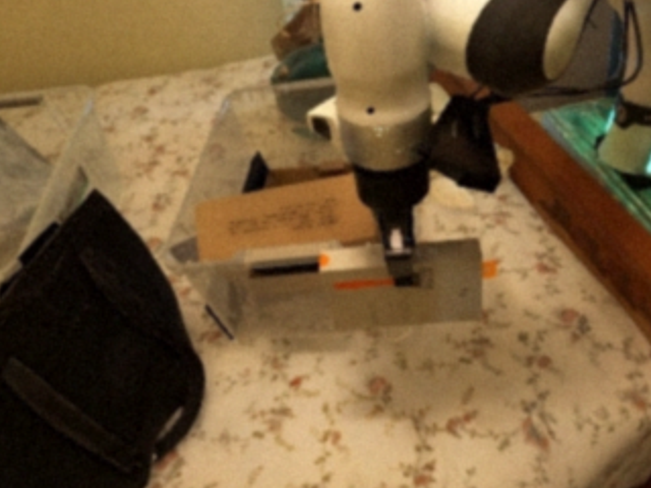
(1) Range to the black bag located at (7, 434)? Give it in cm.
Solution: 72.0cm
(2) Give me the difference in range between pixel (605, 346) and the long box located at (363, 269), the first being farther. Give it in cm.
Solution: 26.3cm
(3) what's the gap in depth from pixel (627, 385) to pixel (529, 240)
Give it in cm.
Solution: 24.7cm
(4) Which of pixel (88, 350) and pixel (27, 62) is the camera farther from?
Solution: pixel (27, 62)
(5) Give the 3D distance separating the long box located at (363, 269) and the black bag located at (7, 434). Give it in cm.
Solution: 47.8cm
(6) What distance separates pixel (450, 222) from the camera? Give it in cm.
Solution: 116.2cm
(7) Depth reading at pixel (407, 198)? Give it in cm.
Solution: 53.9cm
